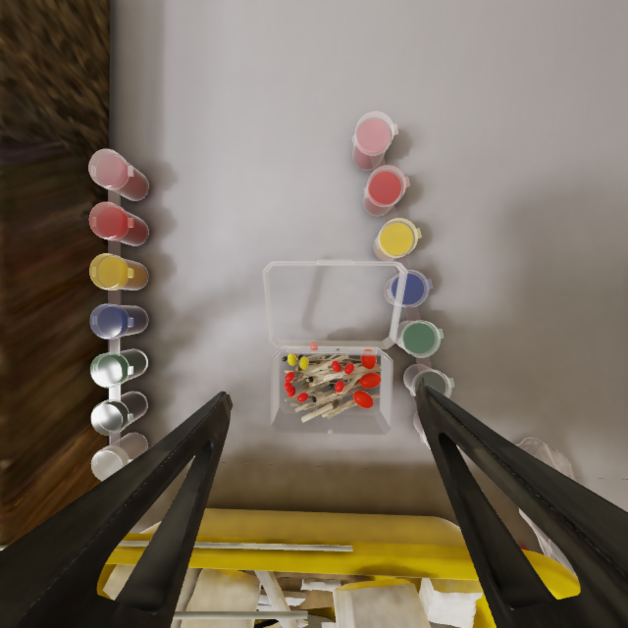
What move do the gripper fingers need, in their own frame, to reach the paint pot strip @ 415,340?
5.7 cm to the right, then 1.2 cm up, then 3.1 cm forward
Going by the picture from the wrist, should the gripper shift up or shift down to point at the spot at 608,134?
Up
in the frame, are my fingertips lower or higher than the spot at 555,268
Lower
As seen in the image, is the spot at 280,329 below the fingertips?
No
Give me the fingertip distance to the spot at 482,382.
12.4 cm
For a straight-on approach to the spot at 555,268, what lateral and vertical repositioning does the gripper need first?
16.2 cm to the right, then 4.5 cm up
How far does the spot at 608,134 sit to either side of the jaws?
19.2 cm to the right
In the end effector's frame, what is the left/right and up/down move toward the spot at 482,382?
11.6 cm to the right, then 2.8 cm down
